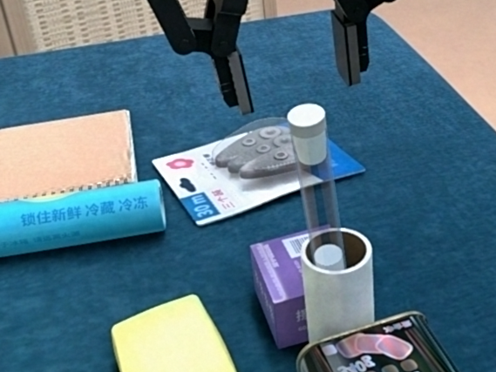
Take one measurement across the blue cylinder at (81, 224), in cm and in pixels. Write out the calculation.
Actual size ≈ 4.5 cm
Edges: (76, 191), (84, 243)
Size in pixels = sqrt((84 - 76)^2 + (243 - 191)^2) = 53 px
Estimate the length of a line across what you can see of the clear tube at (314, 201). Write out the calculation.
Actual size ≈ 2.0 cm
Edges: (302, 203), (336, 198)
Size in pixels = sqrt((336 - 302)^2 + (203 - 198)^2) = 34 px
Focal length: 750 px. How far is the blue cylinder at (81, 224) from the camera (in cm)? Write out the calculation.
Distance = focal length * actual size / size in pixels = 750 * 4.5 / 53 = 63.7 cm
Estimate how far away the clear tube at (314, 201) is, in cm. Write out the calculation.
Distance = focal length * actual size / size in pixels = 750 * 2.0 / 34 = 44.1 cm
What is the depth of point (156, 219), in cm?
64.1
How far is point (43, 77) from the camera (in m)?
0.945
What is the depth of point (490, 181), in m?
0.714
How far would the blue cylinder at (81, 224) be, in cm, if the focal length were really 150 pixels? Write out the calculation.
Distance = focal length * actual size / size in pixels = 150 * 4.5 / 53 = 12.7 cm
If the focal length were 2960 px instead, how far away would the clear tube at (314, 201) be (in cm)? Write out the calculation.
Distance = focal length * actual size / size in pixels = 2960 * 2.0 / 34 = 174.1 cm
